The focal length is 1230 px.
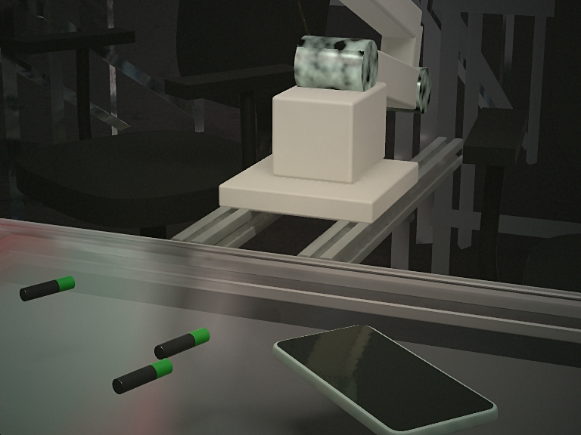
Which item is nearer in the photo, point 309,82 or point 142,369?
point 142,369

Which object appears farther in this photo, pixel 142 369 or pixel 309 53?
pixel 309 53

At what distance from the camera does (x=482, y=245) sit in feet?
6.017

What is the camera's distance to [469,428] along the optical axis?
0.709 m

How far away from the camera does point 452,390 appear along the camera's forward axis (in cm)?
74.0

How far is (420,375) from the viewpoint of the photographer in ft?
2.494

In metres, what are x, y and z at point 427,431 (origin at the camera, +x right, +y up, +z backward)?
(0.077, -0.121, -0.693)

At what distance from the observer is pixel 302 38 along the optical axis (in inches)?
46.67

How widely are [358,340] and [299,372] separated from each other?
0.057 metres

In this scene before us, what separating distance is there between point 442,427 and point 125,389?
0.194 meters

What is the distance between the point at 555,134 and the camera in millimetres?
1962

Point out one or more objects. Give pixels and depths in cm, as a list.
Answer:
- phone (346, 366): 77.3 cm
- battery (164, 367): 77.3 cm

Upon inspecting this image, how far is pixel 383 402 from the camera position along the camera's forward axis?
723mm

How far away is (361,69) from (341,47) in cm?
3.0

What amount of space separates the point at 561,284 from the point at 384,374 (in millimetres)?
1056

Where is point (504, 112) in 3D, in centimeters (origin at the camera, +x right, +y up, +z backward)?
(32.3, 15.8, -186.0)

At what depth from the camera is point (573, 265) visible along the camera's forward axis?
184.4 centimetres

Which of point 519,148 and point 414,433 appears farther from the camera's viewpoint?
point 519,148
